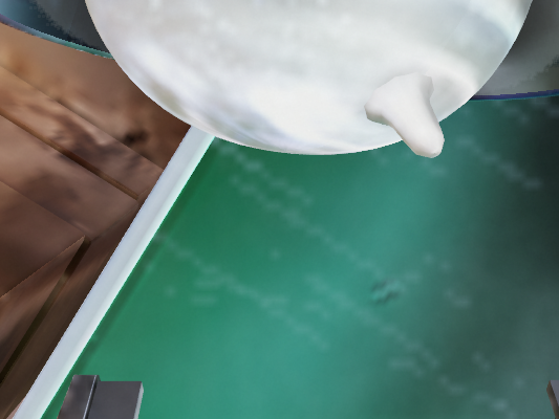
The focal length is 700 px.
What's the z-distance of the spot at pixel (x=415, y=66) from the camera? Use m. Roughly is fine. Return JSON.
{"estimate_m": 0.12}
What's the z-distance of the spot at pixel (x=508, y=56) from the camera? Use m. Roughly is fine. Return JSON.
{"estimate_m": 0.17}
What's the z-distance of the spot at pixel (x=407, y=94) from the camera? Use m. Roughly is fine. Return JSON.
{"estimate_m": 0.12}
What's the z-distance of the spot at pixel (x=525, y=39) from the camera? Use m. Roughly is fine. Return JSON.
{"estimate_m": 0.17}
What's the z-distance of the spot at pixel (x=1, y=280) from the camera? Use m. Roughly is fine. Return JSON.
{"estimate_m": 0.47}
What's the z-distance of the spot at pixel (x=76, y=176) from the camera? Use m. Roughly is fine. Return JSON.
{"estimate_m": 0.77}
